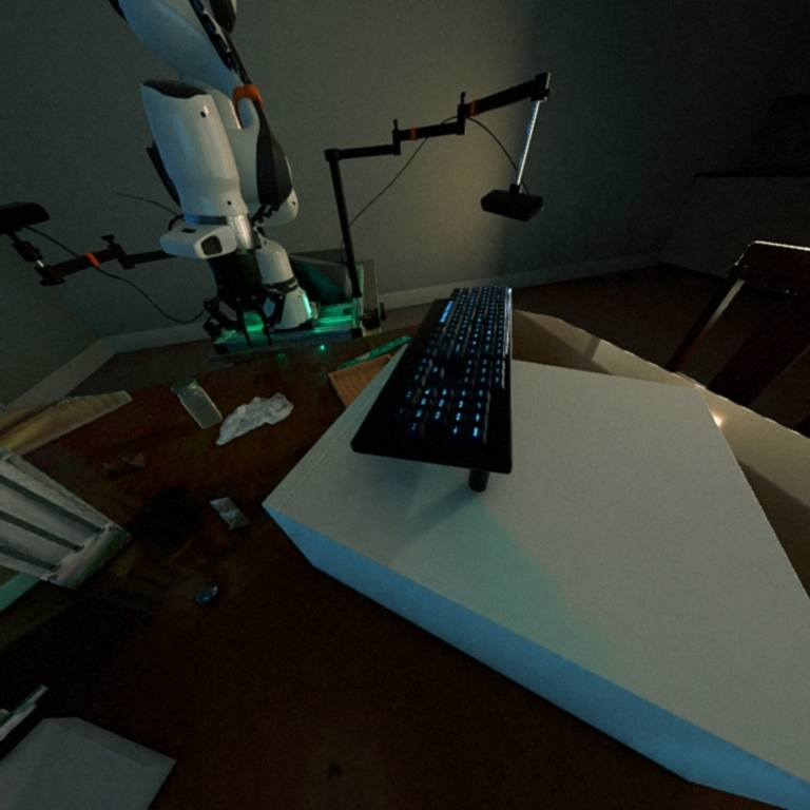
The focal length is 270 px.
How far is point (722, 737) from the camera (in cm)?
13.6
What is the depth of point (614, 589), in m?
0.18
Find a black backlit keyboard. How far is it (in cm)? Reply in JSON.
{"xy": [440, 421], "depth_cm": 22.7}
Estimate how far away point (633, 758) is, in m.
0.23
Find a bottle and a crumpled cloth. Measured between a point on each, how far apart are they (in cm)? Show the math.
Bottle: pixel (206, 418), depth ~ 58.3 cm
Crumpled cloth: pixel (278, 409), depth ~ 61.4 cm
Gap across the image ~ 14.5 cm
Depth gap = 61.4 - 58.3 = 3.1 cm
Distance = sqrt(gap across the image**2 + depth gap**2) = sqrt(14.5**2 + 3.1**2) = 14.8 cm
